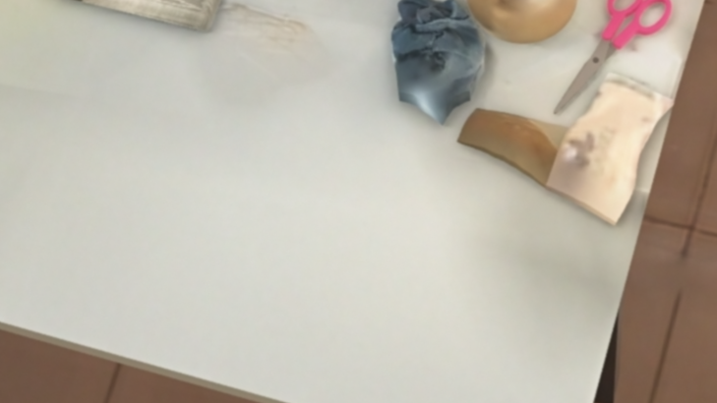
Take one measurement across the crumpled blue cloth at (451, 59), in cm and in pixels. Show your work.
Actual size ≈ 8.5 cm
Opposite edges: (393, 59), (483, 59)
Size in the image = 483 - 393 = 90 px
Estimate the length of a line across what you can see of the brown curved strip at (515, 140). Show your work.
Actual size ≈ 9.3 cm
Opposite edges: (465, 121), (555, 156)
Size in the image = √((555 - 465)² + (156 - 121)²) = 97 px
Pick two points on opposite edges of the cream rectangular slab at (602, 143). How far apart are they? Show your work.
Actual size ≈ 7.2 cm
Opposite edges: (569, 127), (638, 160)
Size in the image = √((638 - 569)² + (160 - 127)²) = 76 px
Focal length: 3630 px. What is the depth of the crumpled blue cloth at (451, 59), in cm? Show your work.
Distance from the camera = focal length · actual size / size in the image = 3630 · 8.5 / 90 = 342.8 cm
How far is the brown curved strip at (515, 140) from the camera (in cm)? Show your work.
Distance from the camera = focal length · actual size / size in the image = 3630 · 9.3 / 97 = 348.0 cm
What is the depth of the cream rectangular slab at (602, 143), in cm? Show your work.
Distance from the camera = focal length · actual size / size in the image = 3630 · 7.2 / 76 = 343.9 cm
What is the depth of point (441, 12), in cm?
344.8
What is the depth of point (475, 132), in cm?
340.6
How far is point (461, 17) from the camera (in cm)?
345.3
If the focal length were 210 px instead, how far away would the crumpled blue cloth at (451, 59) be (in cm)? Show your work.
Distance from the camera = focal length · actual size / size in the image = 210 · 8.5 / 90 = 19.8 cm
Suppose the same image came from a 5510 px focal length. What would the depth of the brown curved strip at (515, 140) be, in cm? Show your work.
Distance from the camera = focal length · actual size / size in the image = 5510 · 9.3 / 97 = 528.3 cm
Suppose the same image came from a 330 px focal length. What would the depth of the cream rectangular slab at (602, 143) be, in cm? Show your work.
Distance from the camera = focal length · actual size / size in the image = 330 · 7.2 / 76 = 31.3 cm
